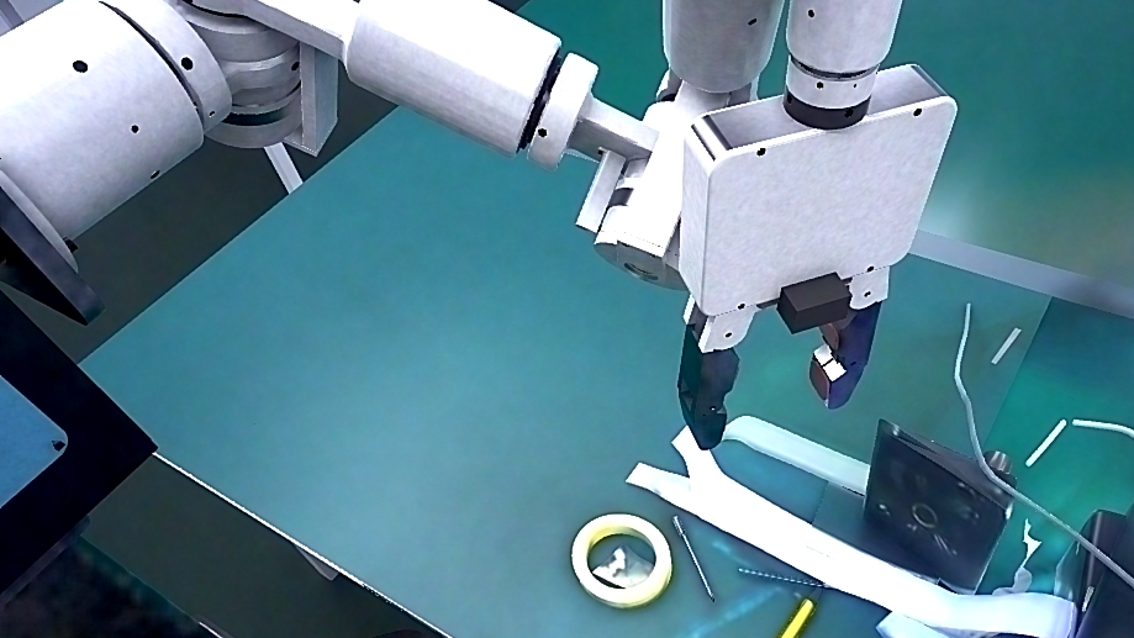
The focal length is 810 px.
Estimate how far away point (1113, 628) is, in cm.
64.3
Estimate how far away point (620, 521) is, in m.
0.922
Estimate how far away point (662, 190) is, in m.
0.572
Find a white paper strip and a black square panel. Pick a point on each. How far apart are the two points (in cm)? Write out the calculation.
White paper strip: at (935, 628), depth ≈ 82.1 cm
Black square panel: at (959, 521), depth ≈ 76.5 cm
Gap in the image plane ≈ 11.5 cm
Depth gap = 82.1 − 76.5 = 5.6 cm
Straight-line distance = √(gap in the image plane² + depth gap²) = √(11.5² + 5.6²) = 12.8 cm
